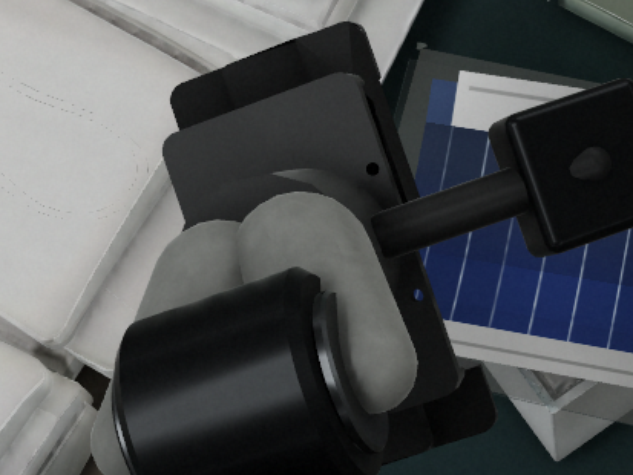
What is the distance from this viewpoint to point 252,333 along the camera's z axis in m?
0.437

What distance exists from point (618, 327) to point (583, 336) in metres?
0.019

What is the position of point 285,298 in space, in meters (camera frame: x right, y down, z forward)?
(-0.007, 0.014, 0.441)

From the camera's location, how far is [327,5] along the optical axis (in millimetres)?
1071

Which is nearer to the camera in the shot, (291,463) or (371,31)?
(291,463)

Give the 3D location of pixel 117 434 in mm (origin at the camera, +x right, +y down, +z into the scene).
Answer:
(-49, 48, 451)

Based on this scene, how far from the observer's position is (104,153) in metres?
1.088

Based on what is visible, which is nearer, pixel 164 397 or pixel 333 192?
pixel 164 397

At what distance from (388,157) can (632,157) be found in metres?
0.074

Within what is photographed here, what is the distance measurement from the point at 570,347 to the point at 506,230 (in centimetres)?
7.5

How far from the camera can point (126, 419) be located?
44.1cm

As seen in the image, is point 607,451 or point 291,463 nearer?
point 291,463

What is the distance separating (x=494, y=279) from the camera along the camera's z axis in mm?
969

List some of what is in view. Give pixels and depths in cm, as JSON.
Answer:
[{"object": "white slab", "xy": [69, 68], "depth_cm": 111.0}]

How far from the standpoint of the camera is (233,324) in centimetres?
44.1

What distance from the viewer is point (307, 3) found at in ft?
3.503

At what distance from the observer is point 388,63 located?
1.099 metres

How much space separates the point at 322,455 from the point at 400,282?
0.411 feet
